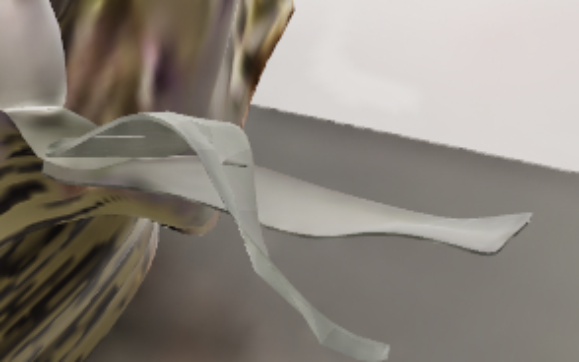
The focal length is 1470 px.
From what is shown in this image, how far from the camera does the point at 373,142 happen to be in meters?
0.392

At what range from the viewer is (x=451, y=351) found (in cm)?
34.6

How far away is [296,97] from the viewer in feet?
1.305

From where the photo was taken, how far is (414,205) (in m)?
0.377

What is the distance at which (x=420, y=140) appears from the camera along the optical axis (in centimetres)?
39.0

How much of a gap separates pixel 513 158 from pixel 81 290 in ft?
0.422

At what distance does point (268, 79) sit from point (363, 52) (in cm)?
2.9

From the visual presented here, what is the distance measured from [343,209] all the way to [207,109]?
0.061m

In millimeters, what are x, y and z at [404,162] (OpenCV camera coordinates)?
(30, -5, 388)

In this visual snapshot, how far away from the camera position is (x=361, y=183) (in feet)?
1.252

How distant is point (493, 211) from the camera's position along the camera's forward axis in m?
0.378

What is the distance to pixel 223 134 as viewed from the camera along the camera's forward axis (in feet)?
0.683

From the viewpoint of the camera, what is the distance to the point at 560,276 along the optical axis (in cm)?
36.4

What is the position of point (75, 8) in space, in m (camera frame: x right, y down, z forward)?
(-0.037, -0.030, 0.254)

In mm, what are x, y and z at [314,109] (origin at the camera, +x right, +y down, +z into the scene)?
(7, -19, 395)
